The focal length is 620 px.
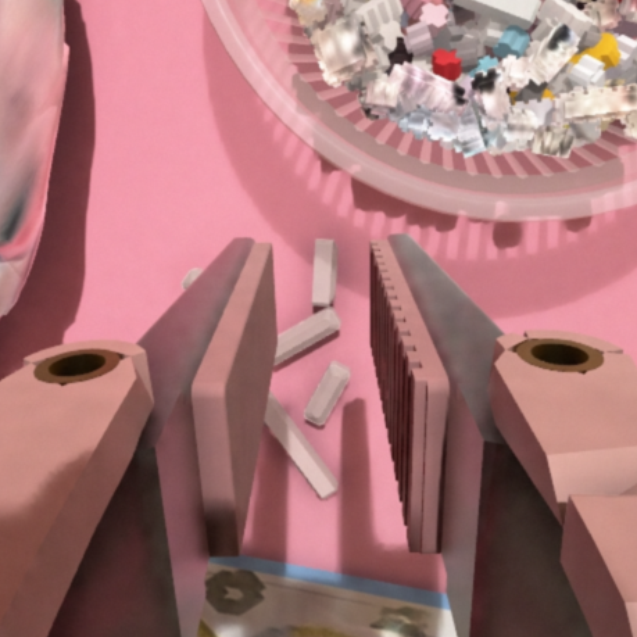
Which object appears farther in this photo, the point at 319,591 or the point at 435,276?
the point at 319,591

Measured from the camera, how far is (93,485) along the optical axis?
0.034 m

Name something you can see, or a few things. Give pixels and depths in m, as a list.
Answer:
- small brick (325,260): 0.187 m

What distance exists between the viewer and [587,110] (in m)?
0.145

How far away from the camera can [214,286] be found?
0.081 meters

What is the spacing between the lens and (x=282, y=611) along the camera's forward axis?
0.706 ft

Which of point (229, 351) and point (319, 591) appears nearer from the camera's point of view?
point (229, 351)

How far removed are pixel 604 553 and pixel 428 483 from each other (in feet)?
0.108

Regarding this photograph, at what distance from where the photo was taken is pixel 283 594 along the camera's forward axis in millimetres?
214

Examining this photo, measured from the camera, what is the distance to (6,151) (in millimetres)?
156

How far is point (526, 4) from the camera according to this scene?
0.149 metres

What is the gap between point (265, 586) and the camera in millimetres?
214

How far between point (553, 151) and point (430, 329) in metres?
0.100

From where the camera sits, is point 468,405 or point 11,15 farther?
point 11,15

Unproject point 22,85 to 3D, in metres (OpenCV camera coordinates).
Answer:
(-0.074, -0.059, 0.156)

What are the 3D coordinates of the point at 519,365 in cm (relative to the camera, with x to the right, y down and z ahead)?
(1.4, 0.3, 4.3)

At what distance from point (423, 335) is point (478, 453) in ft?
0.072
